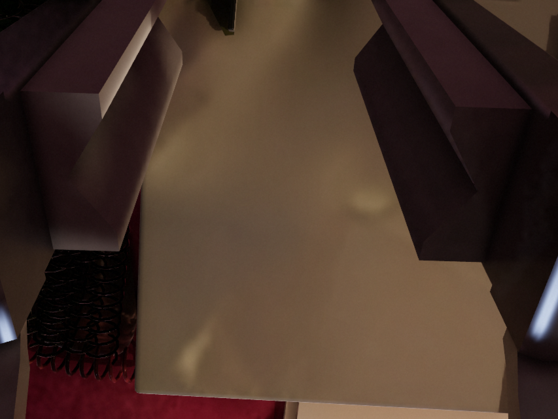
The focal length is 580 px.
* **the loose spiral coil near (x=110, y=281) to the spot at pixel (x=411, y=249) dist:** 0.11 m
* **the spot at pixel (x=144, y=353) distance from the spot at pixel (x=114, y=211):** 0.14 m
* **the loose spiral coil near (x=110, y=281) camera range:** 0.22 m
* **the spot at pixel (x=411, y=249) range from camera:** 0.19 m
